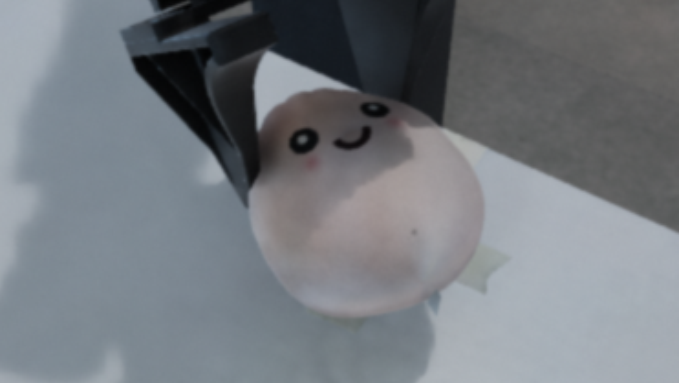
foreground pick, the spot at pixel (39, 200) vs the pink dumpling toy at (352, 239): pink dumpling toy at (352, 239)
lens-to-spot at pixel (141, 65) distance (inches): 16.1
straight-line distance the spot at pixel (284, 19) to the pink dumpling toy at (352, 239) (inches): 24.6
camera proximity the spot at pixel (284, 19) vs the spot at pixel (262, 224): spot at pixel (262, 224)
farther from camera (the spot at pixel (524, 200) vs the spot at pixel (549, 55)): spot at pixel (549, 55)
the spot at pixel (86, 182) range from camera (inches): 20.6
